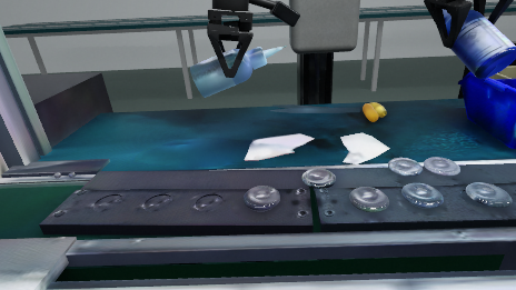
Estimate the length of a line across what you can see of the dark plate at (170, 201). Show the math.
Actual size ~ 26.7 cm
Opposite edges: (62, 202), (311, 202)
Size in pixels = 311 - 62 = 249 px
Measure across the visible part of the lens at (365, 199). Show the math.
Actual size ~ 3.7 cm
Opposite edges: (349, 199), (387, 199)
Size in pixels = 387 - 349 = 38 px
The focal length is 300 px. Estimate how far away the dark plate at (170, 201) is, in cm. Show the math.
Depth = focal length * actual size / size in pixels = 300 * 26.7 / 249 = 32.2 cm
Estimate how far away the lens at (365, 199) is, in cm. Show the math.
Depth = focal length * actual size / size in pixels = 300 * 3.7 / 38 = 29.2 cm
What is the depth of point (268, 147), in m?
0.442
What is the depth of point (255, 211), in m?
0.294
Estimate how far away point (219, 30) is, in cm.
43.0
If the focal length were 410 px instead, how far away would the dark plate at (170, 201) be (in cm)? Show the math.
Depth = focal length * actual size / size in pixels = 410 * 26.7 / 249 = 44.0 cm
